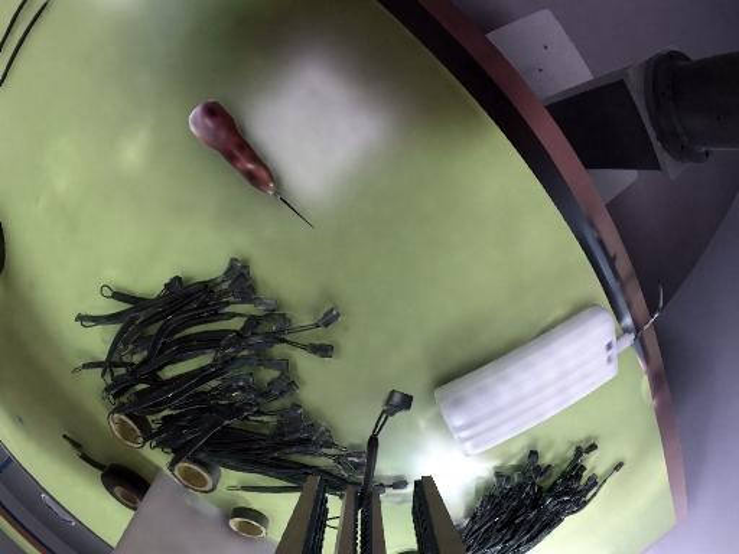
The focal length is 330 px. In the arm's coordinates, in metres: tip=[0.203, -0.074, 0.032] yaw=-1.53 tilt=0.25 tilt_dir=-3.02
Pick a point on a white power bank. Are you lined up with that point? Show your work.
White power bank: pixel (531, 374)
Going straight down, the gripper lands at: (368, 445)
Error right in the image ≈ 0.118 m
Error up in the image ≈ -0.009 m, after correcting for the viewing angle (in raw pixels, the point is above the landing spot)
Image right, in the arm's axes = (cos(yaw), sin(yaw)) = (cos(-1.53), sin(-1.53)) = (0.041, -0.999)
Image up, in the arm's axes = (-sin(yaw), cos(yaw)) = (0.999, 0.041)
Move = error right · image right + error up · image up = 0.118 · (0.041, -0.999) + (-0.009) · (0.999, 0.041) = (-0.004, -0.118) m
Target = tip + move = (0.203, -0.074) + (-0.004, -0.118) = (0.199, -0.192) m
Length of the move = √((-0.004)² + (-0.118)²) = 0.118 m
Lined up (within 0.02 m)? 0.118 ≥ 0.02, so no
